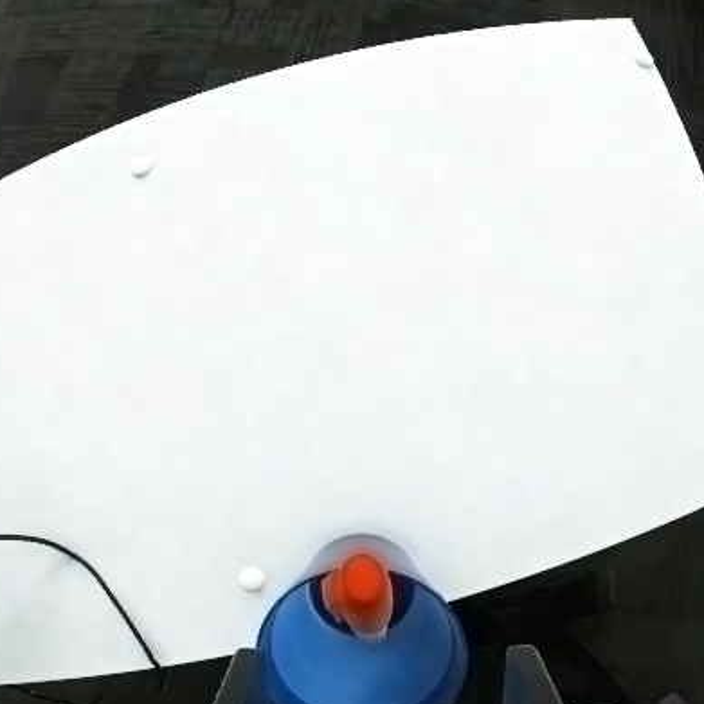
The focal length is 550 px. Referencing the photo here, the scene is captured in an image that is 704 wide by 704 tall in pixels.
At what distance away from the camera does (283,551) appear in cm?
25.8

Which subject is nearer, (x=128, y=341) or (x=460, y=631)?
(x=460, y=631)

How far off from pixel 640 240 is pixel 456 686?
23.8cm

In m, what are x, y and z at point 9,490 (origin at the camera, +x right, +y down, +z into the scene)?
(-0.194, 0.074, 0.263)

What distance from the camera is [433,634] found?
210mm

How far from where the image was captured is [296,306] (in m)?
0.267

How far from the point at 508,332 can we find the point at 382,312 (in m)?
0.063

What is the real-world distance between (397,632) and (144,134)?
0.295 meters

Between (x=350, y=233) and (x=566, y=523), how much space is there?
0.183 meters

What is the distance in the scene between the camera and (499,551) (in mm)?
255

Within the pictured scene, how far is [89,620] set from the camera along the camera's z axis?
25.6 centimetres

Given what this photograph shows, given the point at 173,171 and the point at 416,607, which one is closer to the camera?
the point at 416,607

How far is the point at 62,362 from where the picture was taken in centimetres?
26.7

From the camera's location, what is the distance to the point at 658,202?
0.879 feet

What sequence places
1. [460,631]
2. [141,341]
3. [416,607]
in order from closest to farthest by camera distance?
[460,631] < [416,607] < [141,341]

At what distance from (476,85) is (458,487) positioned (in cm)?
21.5

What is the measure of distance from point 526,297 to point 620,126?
0.401 feet

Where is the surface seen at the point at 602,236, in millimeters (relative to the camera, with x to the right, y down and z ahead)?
(131, -63, 267)

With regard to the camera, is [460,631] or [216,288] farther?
[216,288]

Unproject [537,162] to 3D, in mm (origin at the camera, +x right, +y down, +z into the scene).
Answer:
(97, -102, 271)

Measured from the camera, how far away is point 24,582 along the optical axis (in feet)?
0.848

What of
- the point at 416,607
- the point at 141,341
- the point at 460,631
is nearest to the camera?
the point at 460,631

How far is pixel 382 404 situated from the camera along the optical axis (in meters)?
0.262
